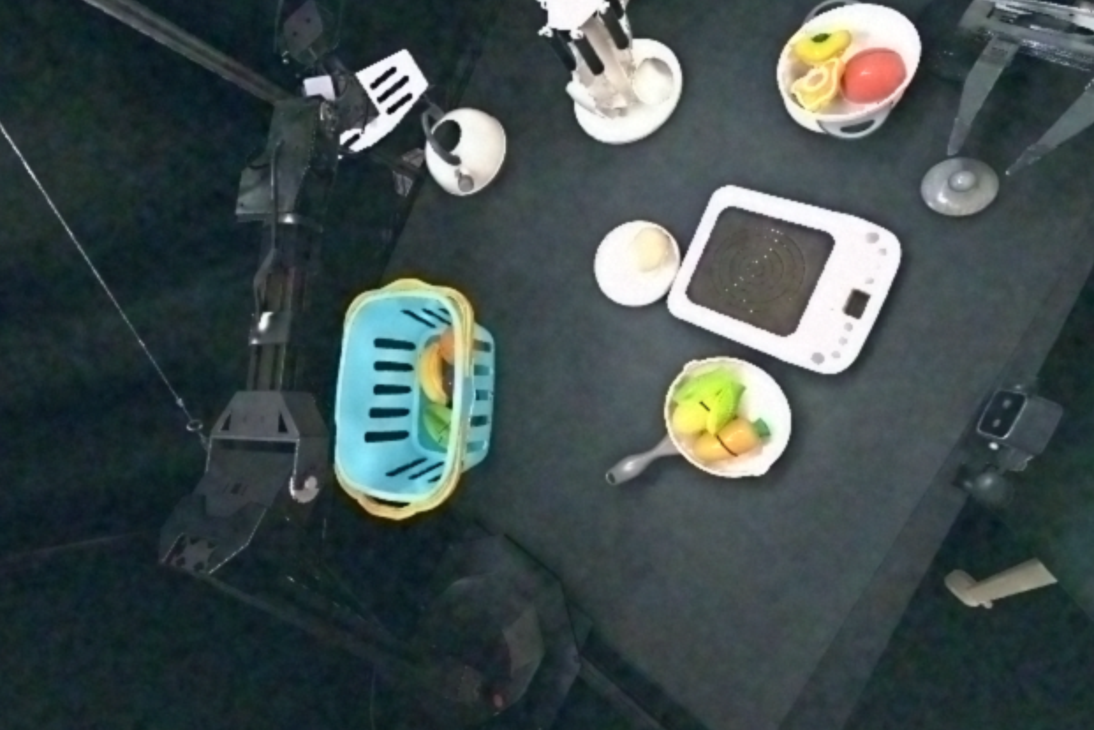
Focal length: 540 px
Query: is the white kettle at (x=462, y=147) over 2 inches wide
1. No
2. Yes
Result: 2. Yes
Query: Compare the stove at (x=830, y=284) with the white kettle at (x=462, y=147): which one is closer to the camera?
1. the white kettle
2. the stove
Result: 2. the stove
Query: Depth estimate for the gray lid at (x=943, y=184), please.
1. 5 inches
2. 20 inches
3. 10 inches
4. 41 inches
Result: 2. 20 inches
Query: Give me the range from the camera to the light blue basket at (x=363, y=328).
1. 14 inches
2. 57 inches
3. 28 inches
4. 7 inches
Result: 3. 28 inches
